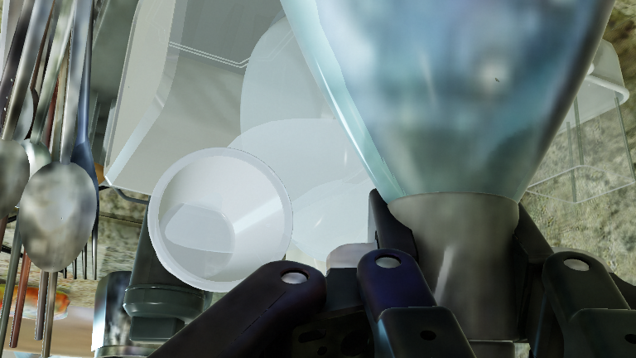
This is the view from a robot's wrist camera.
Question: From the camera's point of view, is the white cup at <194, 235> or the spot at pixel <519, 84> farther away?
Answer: white cup at <194, 235>

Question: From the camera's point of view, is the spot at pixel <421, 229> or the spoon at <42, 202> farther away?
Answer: spoon at <42, 202>

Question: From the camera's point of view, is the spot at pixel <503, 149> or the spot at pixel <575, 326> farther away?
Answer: spot at pixel <503, 149>

